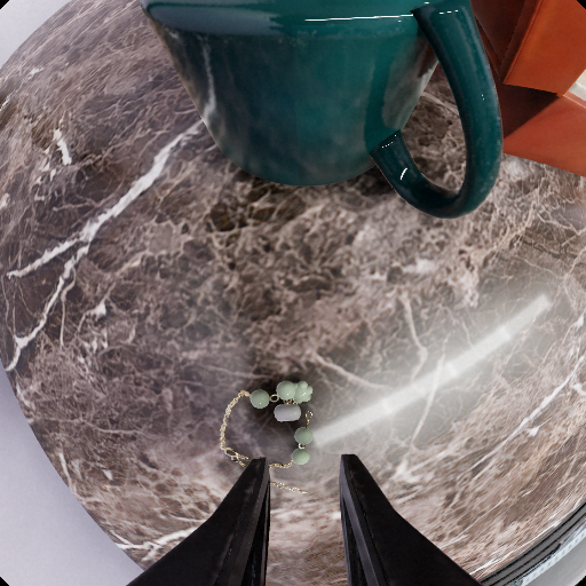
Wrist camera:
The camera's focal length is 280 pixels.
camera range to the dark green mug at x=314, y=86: 1.9 in.
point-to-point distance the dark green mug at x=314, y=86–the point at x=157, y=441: 6.2 in.
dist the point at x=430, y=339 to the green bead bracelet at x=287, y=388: 2.5 in.
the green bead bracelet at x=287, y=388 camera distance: 4.1 in.
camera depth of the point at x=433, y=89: 4.1 in.
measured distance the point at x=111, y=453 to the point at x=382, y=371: 6.1 in.
